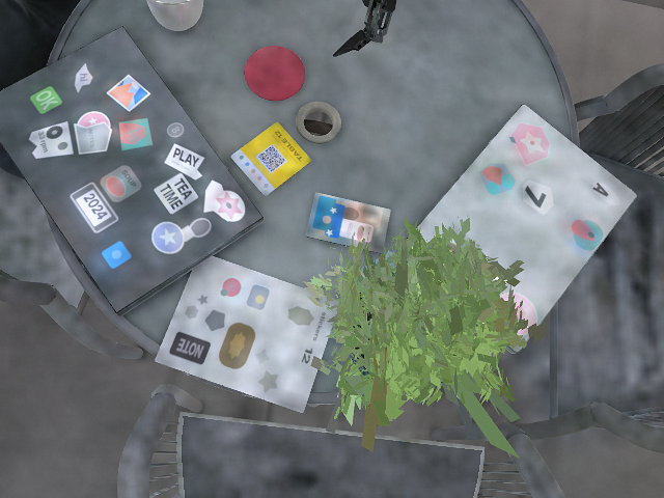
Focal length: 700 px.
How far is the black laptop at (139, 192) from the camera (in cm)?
102.9
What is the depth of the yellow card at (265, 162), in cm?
107.4
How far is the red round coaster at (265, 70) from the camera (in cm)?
107.3
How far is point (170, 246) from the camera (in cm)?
95.2
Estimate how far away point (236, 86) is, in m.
1.053
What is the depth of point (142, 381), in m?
1.642
